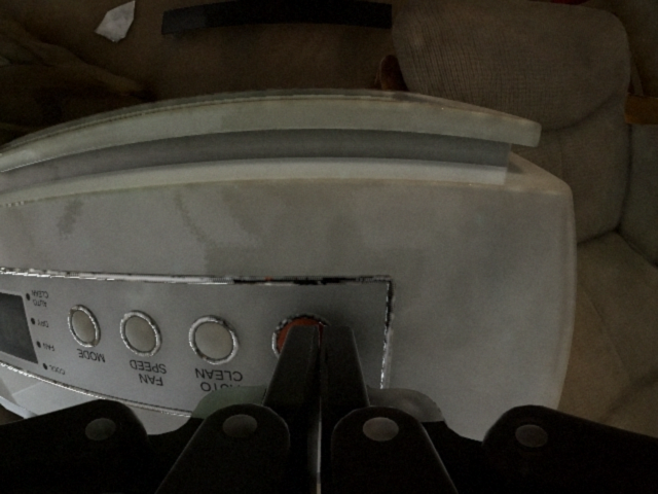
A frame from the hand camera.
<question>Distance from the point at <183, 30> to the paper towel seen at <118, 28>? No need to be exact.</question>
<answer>28 centimetres.</answer>
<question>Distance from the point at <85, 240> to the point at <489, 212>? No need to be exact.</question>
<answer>12 centimetres.</answer>
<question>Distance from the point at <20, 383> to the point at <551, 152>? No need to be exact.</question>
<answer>69 centimetres.</answer>
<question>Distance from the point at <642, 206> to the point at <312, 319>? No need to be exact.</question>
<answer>76 centimetres.</answer>
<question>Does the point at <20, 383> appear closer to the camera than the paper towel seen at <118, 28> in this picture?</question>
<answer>Yep.</answer>
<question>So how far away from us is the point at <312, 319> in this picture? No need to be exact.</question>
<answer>8 centimetres.</answer>
